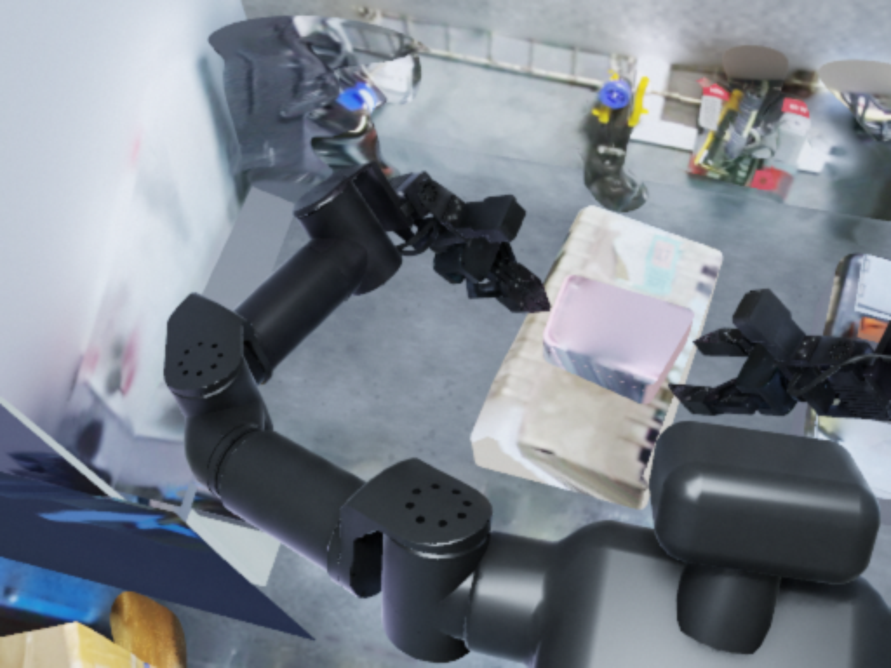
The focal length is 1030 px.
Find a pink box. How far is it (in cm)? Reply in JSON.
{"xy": [576, 367], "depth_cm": 130.9}
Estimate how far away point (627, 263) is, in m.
1.405
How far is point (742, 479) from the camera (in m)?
0.697
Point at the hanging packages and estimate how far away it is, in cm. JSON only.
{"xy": [714, 141], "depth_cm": 136.2}
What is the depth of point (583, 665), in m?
0.746
